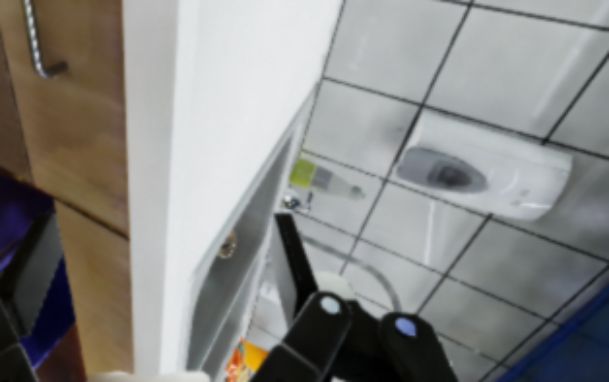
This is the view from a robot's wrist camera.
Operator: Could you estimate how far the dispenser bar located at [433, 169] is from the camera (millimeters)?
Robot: 785 millimeters.
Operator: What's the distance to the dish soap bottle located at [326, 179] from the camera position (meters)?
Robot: 0.899 meters.
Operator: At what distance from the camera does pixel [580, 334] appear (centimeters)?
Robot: 101.8 centimeters.
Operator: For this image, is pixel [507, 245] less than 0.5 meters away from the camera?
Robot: No.
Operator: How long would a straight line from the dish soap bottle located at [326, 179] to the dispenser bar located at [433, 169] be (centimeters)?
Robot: 21.5 centimeters.
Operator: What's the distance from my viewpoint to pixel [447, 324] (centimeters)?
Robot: 119.0 centimeters.
